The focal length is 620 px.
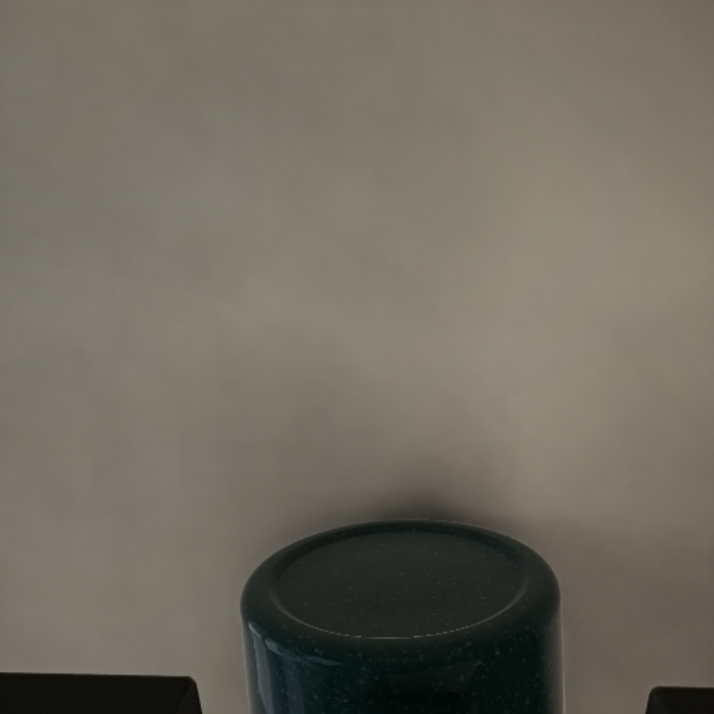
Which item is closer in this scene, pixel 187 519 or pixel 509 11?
pixel 509 11

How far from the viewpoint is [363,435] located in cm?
24.1

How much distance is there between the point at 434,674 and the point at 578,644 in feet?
0.415

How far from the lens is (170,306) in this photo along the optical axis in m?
0.241

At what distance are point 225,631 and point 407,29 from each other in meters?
0.244

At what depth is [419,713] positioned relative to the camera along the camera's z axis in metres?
0.138

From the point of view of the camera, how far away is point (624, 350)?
0.757ft

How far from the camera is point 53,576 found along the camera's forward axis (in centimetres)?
25.5

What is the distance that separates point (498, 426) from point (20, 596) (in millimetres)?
209

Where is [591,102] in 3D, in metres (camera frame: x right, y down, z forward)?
(0.085, -0.092, 0.223)

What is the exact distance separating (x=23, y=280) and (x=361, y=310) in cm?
13.5

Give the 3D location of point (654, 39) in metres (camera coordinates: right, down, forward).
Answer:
(0.106, -0.113, 0.220)

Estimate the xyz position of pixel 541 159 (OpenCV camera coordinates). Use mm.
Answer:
(68, -72, 226)

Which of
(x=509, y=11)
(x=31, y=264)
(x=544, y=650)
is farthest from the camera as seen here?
(x=31, y=264)

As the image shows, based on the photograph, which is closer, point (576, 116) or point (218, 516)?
point (576, 116)

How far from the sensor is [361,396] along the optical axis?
23.9 centimetres

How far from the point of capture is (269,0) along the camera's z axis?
0.228 meters

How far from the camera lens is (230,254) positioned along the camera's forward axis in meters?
0.238

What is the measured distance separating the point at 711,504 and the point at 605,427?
50mm

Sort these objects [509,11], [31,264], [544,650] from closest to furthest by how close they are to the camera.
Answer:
[544,650] < [509,11] < [31,264]

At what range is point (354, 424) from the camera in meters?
0.241

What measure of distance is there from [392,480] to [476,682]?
0.330ft
